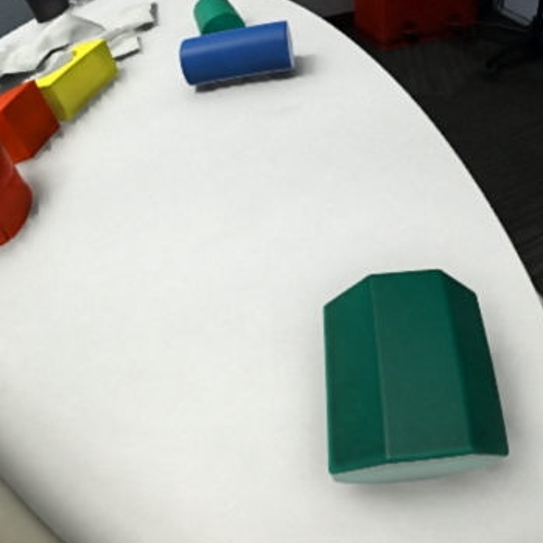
For the green octagonal block at (389,341), is its width over 2.3 inches? (yes/no)
=> No
Please give distance of the green octagonal block at (389,341) from the blue cylinder at (269,49). Report lengths in inches. Roughly is fine.
=> Roughly 7 inches
In terms of depth, which comes first from the camera: the blue cylinder at (269,49) or the green octagonal block at (389,341)?
=> The green octagonal block
Estimate the camera's range to the yellow notched block at (81,89). Report lengths in inches. Roughly is fine.
=> Roughly 9 inches
